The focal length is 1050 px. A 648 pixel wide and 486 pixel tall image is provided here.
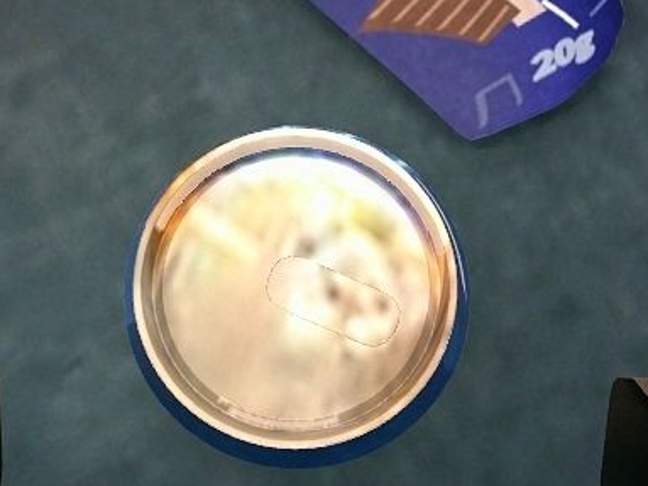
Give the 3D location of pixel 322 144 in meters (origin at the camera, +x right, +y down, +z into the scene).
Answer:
(0.000, -0.018, 0.188)

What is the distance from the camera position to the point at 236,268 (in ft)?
0.603

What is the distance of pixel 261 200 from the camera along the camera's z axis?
0.612 ft

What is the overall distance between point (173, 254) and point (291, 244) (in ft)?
0.069

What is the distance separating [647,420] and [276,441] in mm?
66

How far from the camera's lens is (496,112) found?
0.943ft

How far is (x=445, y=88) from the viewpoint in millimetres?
289

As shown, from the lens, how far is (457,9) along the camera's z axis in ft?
0.941

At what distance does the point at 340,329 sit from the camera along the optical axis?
181mm

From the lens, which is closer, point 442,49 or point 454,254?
point 454,254

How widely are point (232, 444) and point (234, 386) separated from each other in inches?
0.43

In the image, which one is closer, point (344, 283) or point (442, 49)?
point (344, 283)

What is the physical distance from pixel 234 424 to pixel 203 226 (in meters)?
0.035

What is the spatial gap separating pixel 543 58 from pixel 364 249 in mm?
126

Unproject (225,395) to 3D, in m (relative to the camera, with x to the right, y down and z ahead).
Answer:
(-0.017, 0.026, 0.179)

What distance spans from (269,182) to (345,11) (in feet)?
0.399

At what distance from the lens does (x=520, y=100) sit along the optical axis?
0.288 m

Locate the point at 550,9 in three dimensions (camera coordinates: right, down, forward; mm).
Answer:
(62, -64, 287)

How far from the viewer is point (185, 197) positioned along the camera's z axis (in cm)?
18.7

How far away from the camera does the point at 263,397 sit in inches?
7.07
